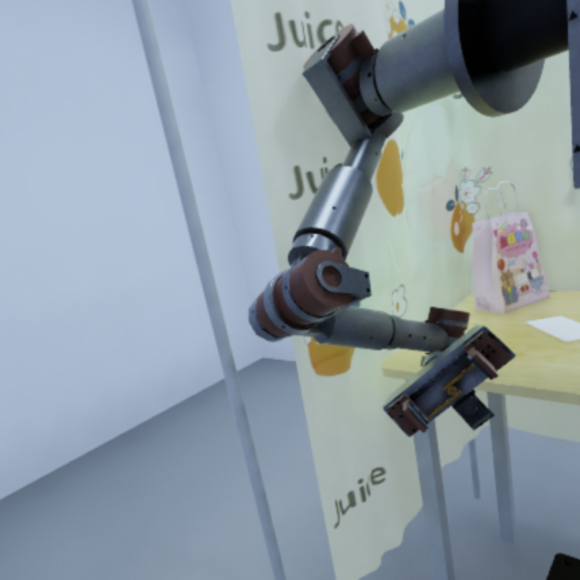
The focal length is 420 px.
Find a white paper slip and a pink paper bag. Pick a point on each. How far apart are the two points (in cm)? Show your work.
White paper slip: pixel (554, 329), depth ≈ 82.0 cm
Pink paper bag: pixel (519, 283), depth ≈ 98.3 cm
Gap in the image plane ≈ 11.2 cm
Depth gap = 98.3 - 82.0 = 16.3 cm
Total distance = sqrt(gap in the image plane^2 + depth gap^2) = sqrt(11.2^2 + 16.3^2) = 19.8 cm
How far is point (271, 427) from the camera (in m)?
2.244
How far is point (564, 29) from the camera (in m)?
0.395
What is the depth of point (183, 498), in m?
1.817
